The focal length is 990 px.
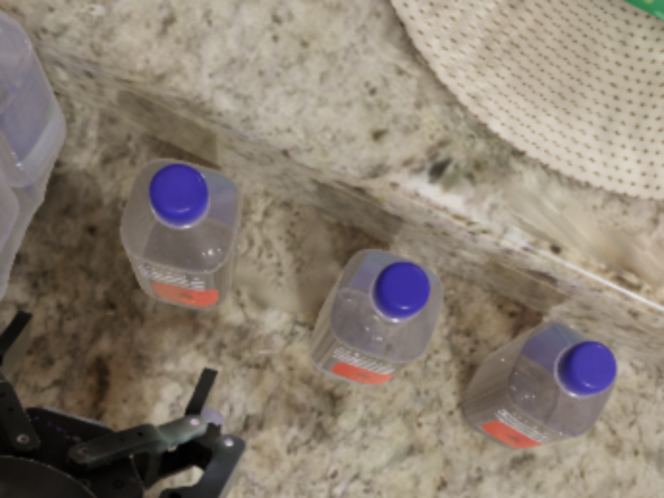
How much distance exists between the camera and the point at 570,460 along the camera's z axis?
0.693 metres

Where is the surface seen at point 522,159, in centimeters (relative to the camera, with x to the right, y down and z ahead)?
(12.1, -5.7, 62.1)

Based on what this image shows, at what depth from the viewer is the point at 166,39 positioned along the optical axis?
24.18 inches

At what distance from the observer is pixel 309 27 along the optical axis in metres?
0.627

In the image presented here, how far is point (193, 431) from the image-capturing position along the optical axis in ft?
1.548

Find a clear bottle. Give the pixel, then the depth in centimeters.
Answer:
[522,371], 56.6 centimeters

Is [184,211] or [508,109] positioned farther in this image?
[508,109]

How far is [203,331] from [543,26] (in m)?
0.306

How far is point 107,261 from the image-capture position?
0.696 metres

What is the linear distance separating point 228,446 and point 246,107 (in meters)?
0.227

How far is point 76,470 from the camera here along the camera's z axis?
1.426ft

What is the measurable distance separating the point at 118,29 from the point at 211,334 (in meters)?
0.207

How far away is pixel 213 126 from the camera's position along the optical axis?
2.062ft

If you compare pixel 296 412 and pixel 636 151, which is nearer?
pixel 636 151

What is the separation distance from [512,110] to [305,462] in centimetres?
27.3

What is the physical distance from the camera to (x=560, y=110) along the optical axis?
628 mm

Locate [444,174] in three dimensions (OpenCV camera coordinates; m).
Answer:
(0.070, -0.046, 0.612)
